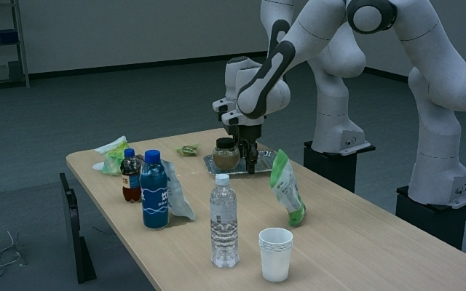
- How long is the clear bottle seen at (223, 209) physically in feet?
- About 0.6ft.
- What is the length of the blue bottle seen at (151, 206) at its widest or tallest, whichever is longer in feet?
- About 0.6ft.
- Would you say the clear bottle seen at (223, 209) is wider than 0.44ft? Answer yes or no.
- No.
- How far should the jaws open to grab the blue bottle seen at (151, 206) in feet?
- About 0.2ft.
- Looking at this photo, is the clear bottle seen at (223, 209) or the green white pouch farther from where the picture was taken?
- The green white pouch.
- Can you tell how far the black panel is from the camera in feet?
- About 8.1ft.
